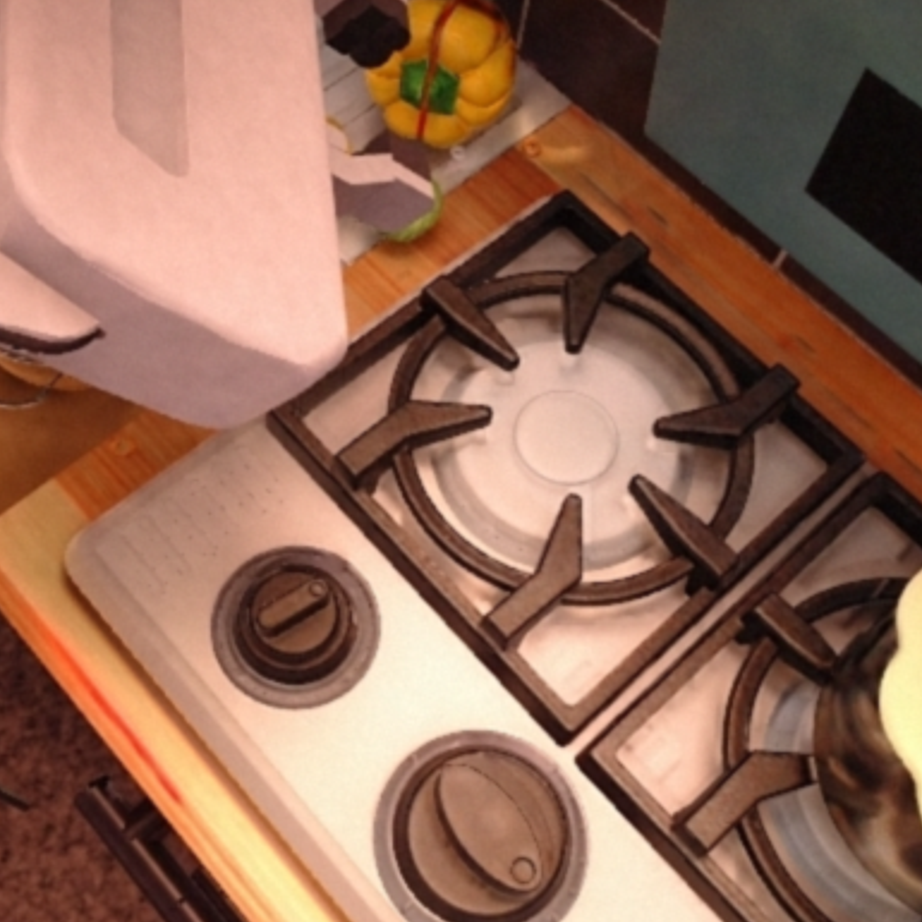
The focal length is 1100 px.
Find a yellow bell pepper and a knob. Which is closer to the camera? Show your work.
Yellow bell pepper: at (484, 73), depth ~ 37.4 cm
Knob: at (487, 805), depth ~ 28.7 cm
Depths: 28.7 < 37.4
Answer: knob
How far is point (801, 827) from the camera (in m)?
0.304
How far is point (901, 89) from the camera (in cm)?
26.1
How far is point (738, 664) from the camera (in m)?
0.327
